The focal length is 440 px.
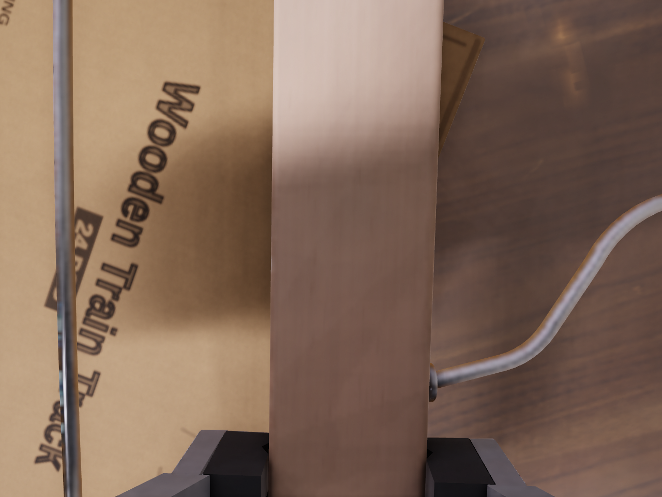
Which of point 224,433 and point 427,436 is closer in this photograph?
point 224,433

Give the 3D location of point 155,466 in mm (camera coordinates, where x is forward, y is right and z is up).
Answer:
(132, -53, -66)

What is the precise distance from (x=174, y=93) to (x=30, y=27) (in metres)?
0.045

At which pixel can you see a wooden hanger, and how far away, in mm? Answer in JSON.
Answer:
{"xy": [360, 188], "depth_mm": 70}

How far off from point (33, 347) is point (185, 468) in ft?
0.292

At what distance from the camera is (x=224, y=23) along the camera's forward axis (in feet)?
0.402

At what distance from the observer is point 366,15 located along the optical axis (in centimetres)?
6.8

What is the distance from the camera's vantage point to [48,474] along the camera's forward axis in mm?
133

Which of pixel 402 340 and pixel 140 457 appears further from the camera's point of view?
pixel 140 457

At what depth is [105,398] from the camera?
0.430 ft

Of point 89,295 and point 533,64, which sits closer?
point 89,295

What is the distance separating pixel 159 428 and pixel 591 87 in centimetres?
21.3

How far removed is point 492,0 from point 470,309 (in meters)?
0.133

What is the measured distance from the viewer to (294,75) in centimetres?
6.9

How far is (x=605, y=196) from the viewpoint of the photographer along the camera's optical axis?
0.190m

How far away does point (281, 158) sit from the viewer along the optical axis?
2.75 inches

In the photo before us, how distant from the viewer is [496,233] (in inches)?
7.57

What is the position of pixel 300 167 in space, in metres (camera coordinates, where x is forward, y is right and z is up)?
(0.070, -0.005, 0.013)
